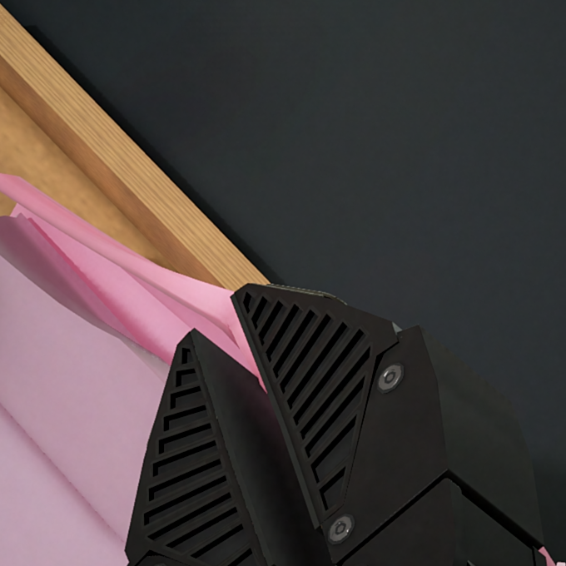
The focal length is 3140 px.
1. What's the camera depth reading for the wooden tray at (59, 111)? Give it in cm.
68 cm
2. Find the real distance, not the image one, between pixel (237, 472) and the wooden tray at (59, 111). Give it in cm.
18 cm
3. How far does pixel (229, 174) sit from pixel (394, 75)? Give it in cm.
5 cm
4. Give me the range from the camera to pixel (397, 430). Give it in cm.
49 cm
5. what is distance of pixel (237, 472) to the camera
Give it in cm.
52 cm
